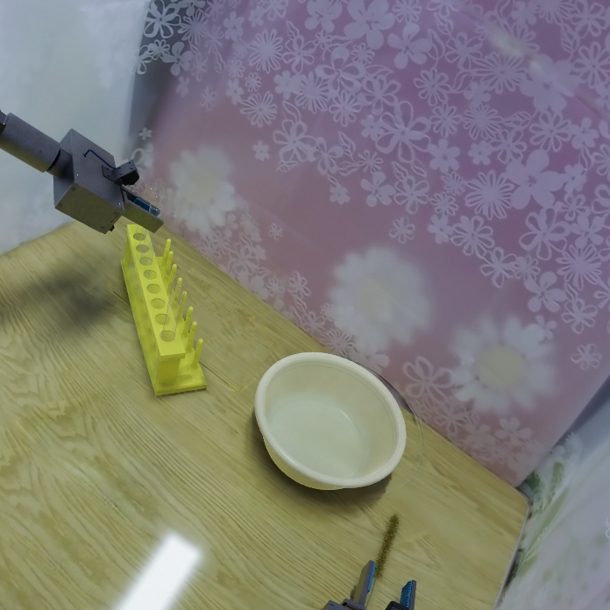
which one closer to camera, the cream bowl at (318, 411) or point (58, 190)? point (58, 190)
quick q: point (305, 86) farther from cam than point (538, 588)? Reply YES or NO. YES
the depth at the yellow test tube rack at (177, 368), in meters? ~0.719 m
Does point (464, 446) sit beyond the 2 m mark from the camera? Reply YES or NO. NO
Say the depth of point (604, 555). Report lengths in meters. ~0.445 m
